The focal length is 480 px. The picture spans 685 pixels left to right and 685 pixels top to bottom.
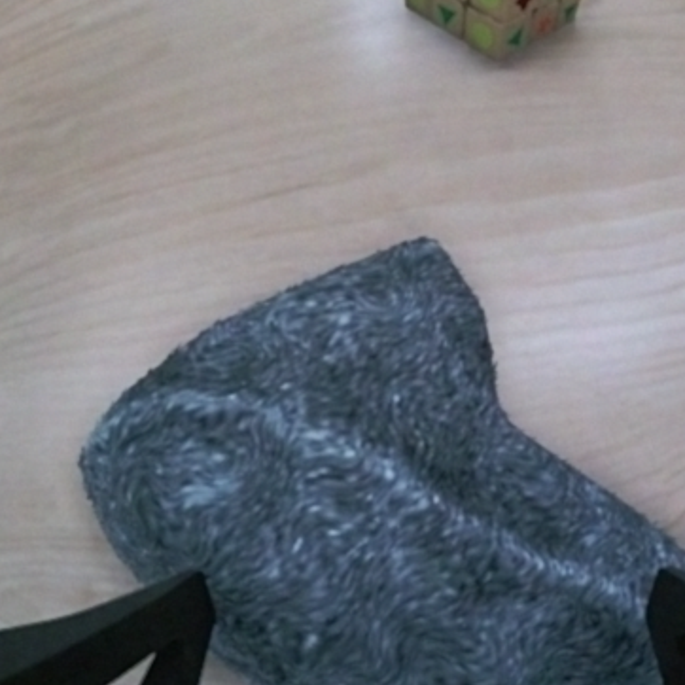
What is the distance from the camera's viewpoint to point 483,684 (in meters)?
0.08

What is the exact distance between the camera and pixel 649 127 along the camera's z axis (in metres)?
0.14

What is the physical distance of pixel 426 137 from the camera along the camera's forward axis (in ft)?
0.49

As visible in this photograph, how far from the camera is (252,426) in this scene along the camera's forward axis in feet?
0.34

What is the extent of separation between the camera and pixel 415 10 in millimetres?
169

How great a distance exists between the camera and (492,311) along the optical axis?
0.13m

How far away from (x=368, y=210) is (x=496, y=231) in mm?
40

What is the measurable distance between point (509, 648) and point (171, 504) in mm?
76

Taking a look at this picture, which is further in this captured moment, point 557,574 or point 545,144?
point 545,144

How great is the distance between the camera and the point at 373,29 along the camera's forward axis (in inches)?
6.74

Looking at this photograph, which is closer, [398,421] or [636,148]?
[398,421]

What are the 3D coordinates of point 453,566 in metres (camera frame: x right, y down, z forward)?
(0.021, 0.047, 0.091)

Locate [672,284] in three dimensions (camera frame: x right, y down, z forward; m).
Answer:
(0.100, -0.016, 0.123)

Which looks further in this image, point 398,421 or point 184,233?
point 184,233

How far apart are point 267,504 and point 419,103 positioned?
0.455 feet

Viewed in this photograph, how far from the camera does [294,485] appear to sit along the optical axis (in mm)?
96

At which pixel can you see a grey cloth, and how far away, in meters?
(460, 578), 0.089 meters

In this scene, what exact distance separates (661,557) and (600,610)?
0.078 ft
